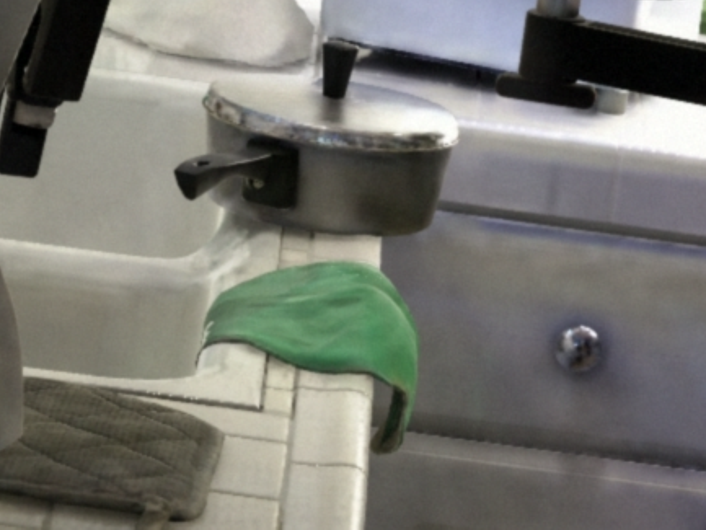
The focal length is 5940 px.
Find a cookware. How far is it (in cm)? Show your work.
Position in the image: (292, 97)
Opposite edges: (218, 78), (443, 106)
Apparent span = √((443 - 218)² + (106 - 78)²) = 227 px
Real span ≈ 13.9 cm
Distance = focal length × real span / apparent span = 5940 × 13.9 / 227 = 363.7 cm
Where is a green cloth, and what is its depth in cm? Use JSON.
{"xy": [344, 300], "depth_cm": 330.7}
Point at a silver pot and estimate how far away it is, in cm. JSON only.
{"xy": [330, 196], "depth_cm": 355.0}
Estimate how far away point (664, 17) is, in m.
4.08
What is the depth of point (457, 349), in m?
3.97
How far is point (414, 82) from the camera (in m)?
4.06
